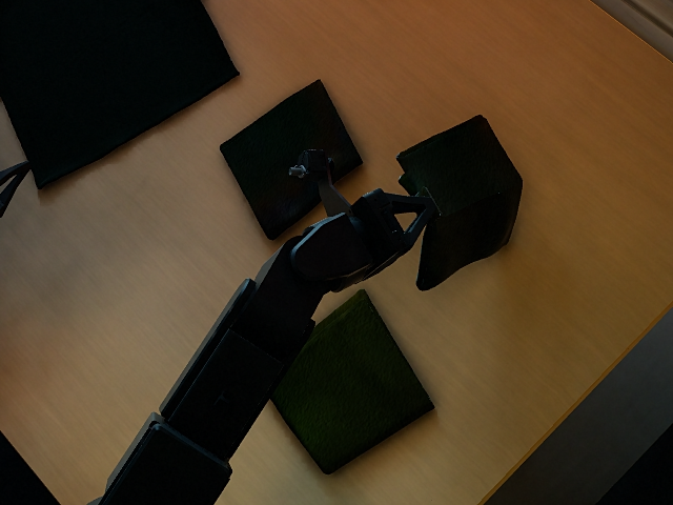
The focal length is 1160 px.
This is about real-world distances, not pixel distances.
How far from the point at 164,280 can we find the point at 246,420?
1.469 feet

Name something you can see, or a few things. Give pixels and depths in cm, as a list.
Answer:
- folded dark green towel (484,172): 128.2 cm

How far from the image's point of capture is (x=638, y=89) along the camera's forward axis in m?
1.358

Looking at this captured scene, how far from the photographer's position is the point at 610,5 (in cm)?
143.5

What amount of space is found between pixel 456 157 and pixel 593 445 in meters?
0.897

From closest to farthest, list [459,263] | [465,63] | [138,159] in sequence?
[459,263]
[465,63]
[138,159]

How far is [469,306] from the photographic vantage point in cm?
135.1

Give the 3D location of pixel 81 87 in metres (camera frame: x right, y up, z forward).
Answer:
(-0.346, 0.223, 1.566)

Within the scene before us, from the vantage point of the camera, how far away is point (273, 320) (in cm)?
106.3

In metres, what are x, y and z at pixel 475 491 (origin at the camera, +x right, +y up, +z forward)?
(0.157, -0.269, 1.298)

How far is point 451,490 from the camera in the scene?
1.306 m

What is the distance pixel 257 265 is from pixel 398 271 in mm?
180

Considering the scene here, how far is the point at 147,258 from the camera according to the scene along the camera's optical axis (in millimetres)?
1482

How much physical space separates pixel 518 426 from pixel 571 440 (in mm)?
742

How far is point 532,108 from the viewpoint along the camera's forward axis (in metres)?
1.388

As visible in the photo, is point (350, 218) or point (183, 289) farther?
point (183, 289)

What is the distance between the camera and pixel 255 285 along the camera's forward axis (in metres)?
1.076

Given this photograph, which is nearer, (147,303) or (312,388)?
(312,388)
